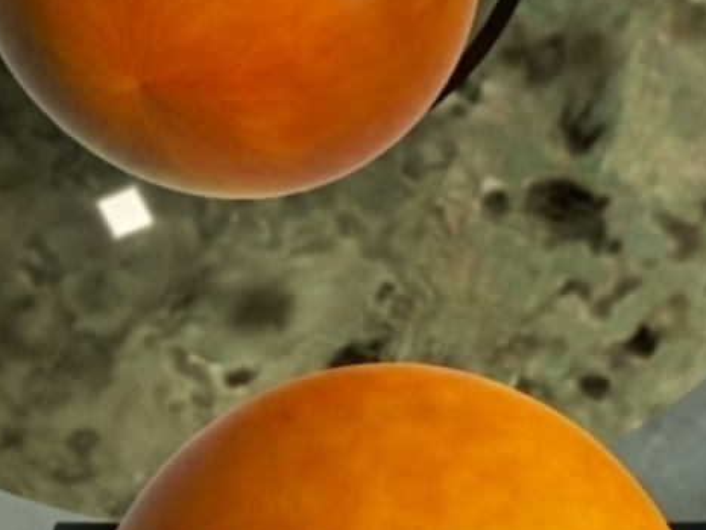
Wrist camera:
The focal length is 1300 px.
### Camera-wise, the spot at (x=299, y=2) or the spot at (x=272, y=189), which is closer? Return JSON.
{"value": "spot at (x=299, y=2)"}

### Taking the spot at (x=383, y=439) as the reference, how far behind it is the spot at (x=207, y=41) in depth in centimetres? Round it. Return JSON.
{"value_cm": 3}

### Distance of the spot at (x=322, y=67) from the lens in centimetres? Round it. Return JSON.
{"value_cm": 15}

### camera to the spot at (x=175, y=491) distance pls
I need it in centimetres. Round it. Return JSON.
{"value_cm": 12}

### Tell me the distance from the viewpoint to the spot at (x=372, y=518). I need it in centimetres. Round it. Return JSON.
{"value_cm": 11}

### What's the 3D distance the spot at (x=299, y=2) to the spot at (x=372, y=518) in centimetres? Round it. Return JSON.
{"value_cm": 6}

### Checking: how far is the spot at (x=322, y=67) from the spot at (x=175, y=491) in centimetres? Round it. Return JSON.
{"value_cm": 6}

